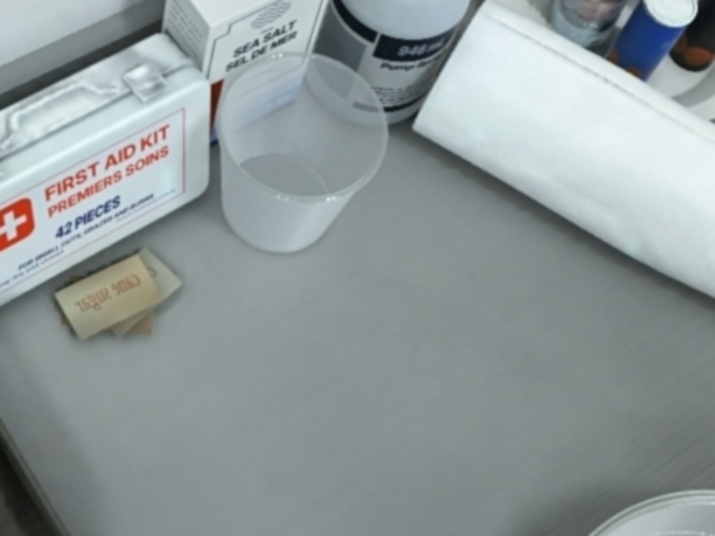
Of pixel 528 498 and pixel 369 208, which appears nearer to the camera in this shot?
pixel 528 498

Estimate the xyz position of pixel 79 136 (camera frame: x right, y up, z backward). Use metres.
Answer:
(-0.171, 0.081, -0.876)

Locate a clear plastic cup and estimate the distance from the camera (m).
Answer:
(278,141), 1.035 m

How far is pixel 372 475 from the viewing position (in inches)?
37.95

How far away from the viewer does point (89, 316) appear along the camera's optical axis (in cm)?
95.9

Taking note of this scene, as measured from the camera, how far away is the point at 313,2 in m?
0.942

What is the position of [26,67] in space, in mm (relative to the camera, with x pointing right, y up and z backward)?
(-216, 131, -927)

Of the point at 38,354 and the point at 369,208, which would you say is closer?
the point at 38,354

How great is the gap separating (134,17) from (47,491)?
0.318 m

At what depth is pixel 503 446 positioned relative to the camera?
99.1 cm

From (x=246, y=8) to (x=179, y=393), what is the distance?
259mm

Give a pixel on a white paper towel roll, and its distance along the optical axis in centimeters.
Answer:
(629, 168), 99.5 centimeters

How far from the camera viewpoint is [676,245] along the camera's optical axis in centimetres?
100.9

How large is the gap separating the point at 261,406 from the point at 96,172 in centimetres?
19.3

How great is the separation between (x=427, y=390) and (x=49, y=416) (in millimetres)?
255

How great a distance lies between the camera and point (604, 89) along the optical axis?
39.55 inches

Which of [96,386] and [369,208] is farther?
[369,208]

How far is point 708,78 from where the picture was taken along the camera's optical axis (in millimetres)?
1151

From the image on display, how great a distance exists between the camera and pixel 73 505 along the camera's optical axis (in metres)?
0.914
